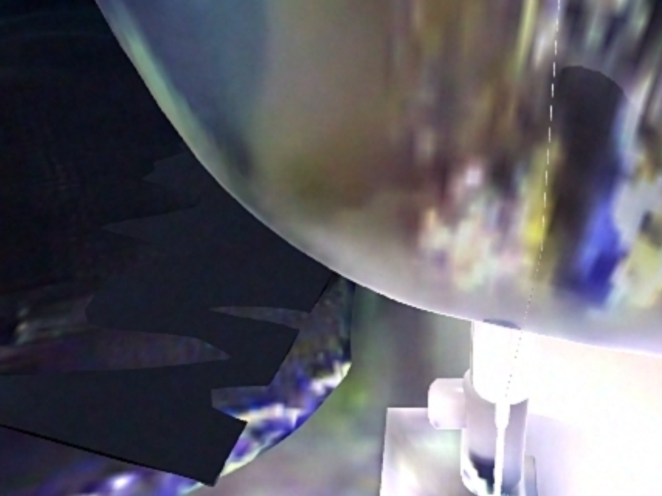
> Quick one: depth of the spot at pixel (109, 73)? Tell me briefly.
Estimated at 17.9 centimetres.
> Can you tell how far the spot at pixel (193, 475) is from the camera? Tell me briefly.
Roughly 11.2 centimetres from the viewpoint.
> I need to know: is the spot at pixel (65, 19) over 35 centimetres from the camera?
No.
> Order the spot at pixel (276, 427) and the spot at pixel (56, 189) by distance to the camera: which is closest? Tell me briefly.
Pretty sure it's the spot at pixel (276, 427).
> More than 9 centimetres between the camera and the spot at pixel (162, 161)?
Yes.
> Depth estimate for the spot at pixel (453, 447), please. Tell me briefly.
Around 14.4 centimetres.
